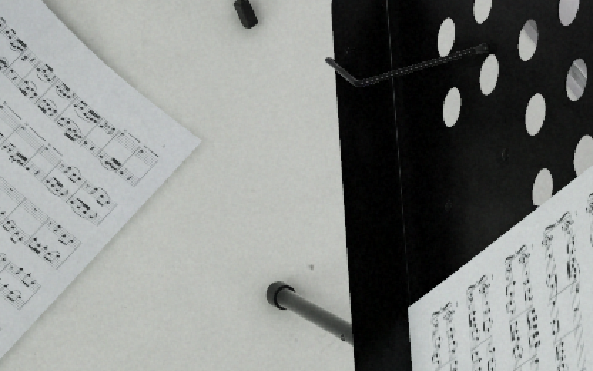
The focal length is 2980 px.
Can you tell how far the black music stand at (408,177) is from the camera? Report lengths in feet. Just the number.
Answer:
5.5
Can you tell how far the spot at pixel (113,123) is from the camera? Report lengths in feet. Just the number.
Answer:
7.1
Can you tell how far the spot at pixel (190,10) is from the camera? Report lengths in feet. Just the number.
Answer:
7.3
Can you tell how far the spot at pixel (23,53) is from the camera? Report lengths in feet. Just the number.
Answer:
7.1
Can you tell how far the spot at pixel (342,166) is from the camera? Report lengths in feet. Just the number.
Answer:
5.5
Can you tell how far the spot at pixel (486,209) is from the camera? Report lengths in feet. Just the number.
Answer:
5.2
